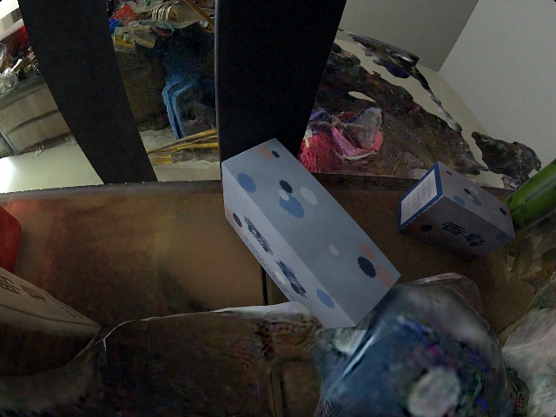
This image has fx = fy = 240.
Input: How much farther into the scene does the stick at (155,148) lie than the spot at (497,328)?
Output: 117.7 centimeters
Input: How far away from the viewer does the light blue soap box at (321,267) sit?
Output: 9.8 centimeters
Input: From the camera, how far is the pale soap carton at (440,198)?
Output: 13.6 centimeters
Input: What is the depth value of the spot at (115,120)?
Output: 51.2 centimeters
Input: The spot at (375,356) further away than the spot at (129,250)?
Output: no
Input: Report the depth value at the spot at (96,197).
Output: 15.7 centimeters
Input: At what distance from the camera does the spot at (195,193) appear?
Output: 17.4 centimeters
